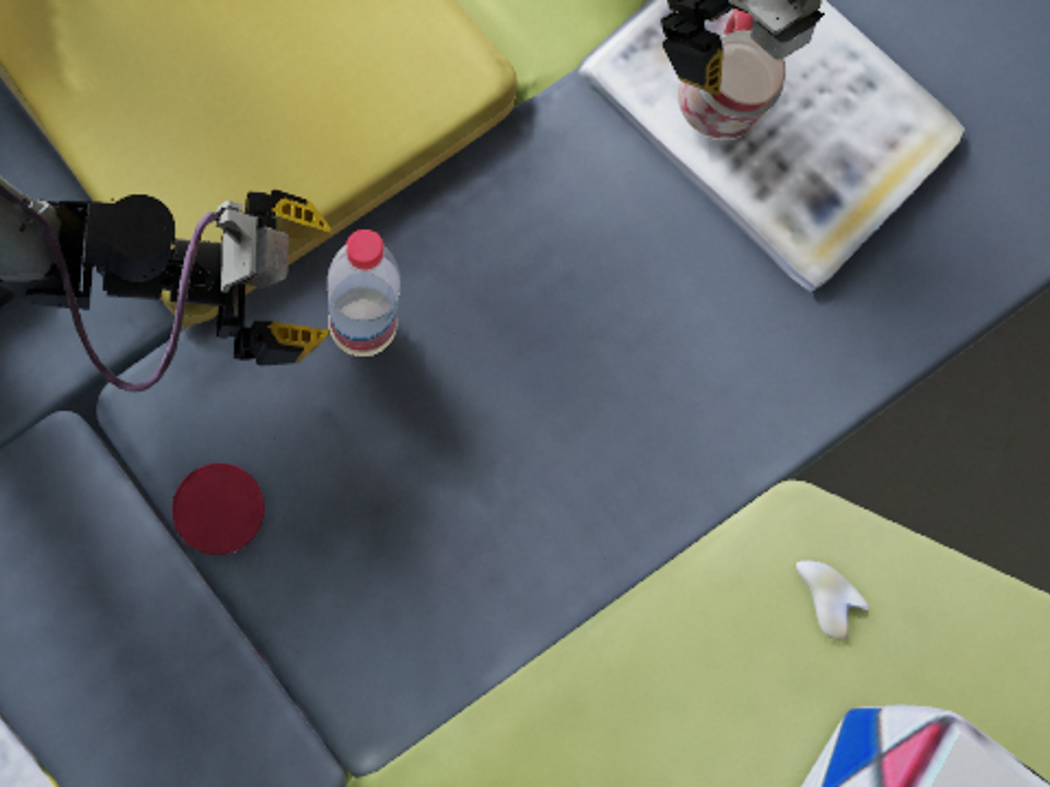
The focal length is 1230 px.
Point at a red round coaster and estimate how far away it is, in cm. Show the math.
Pixel: (219, 519)
Edges: (172, 509), (264, 509)
Apparent size = 264 - 172 = 92 px
Physical size ≈ 8.9 cm
Distance from the camera = focal length × physical size / apparent size = 1230 × 8.9 / 92 = 119.0 cm
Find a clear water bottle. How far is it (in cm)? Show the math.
Pixel: (359, 289)
Edges: (328, 300), (398, 300)
Apparent size = 398 - 328 = 70 px
Physical size ≈ 6.3 cm
Distance from the camera = focal length × physical size / apparent size = 1230 × 6.3 / 70 = 110.7 cm
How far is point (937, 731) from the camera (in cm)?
95.6
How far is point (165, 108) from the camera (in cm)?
125.8
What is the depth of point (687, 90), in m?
1.24
